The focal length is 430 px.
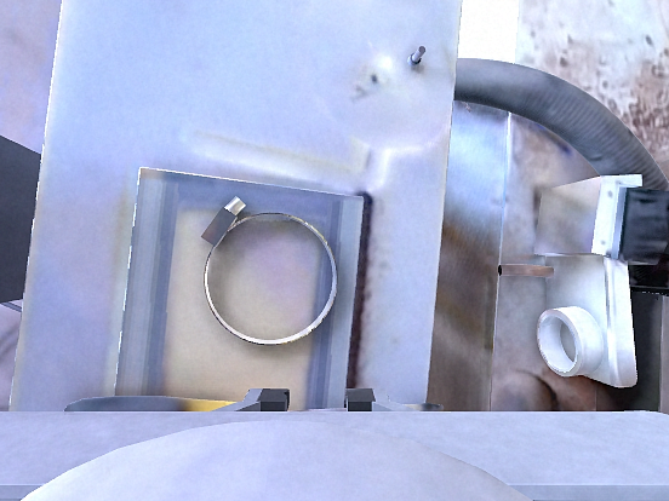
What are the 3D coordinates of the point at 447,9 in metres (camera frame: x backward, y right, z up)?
(-0.305, 0.080, 0.170)

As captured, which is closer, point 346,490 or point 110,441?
point 346,490

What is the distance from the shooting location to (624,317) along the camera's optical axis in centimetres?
43.7

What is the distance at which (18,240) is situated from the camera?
394mm

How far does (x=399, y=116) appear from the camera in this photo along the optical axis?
0.298 metres

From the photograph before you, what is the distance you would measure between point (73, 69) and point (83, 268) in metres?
0.121

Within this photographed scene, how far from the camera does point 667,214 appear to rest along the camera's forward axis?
441mm

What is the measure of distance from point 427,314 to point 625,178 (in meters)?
0.294

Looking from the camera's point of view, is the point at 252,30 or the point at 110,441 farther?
the point at 252,30

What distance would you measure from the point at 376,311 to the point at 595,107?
1.181ft

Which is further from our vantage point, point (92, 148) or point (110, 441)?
point (92, 148)

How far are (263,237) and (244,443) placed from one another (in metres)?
0.239

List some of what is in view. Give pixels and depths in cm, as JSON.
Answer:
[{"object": "white plastic fitting", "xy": [630, 219], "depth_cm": 43.3}, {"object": "hose clamp", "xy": [219, 220], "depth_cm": 25.3}]

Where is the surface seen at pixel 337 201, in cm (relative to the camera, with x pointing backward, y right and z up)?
(-28.1, 0.2, 3.2)

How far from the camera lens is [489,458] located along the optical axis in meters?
0.089

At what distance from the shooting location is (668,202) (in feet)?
1.449

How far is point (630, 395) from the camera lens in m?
0.485

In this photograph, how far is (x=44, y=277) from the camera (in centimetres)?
25.8
